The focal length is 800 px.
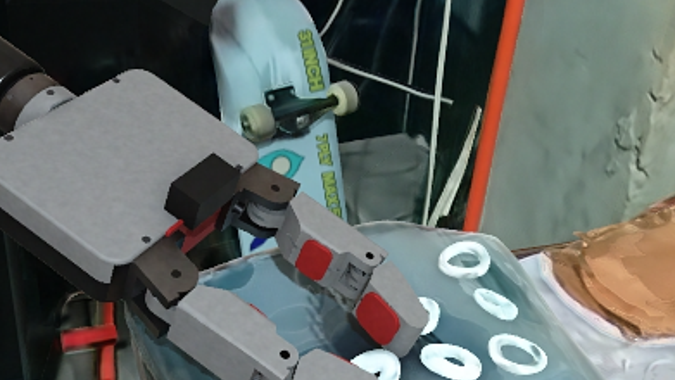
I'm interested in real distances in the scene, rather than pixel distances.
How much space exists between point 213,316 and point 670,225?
0.482 meters

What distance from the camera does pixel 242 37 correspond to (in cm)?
120.0

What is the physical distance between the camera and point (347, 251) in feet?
1.688

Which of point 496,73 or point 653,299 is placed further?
point 496,73

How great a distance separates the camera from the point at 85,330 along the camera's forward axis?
4.489 ft

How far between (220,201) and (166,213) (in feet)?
0.107

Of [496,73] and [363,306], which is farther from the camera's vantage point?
[496,73]

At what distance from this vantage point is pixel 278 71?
1239 millimetres

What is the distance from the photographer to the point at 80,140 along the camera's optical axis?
1.651ft

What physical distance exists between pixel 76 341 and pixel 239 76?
1.734 feet

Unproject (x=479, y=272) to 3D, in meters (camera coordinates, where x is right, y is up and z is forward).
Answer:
(0.108, -0.063, 0.604)

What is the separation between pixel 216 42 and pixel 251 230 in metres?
0.679

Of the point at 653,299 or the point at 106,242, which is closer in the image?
the point at 106,242

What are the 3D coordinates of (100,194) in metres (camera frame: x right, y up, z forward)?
(-0.138, -0.002, 0.479)

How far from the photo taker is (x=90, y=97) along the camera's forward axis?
53.2cm

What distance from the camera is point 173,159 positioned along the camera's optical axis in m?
0.517

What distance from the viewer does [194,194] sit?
1.546ft
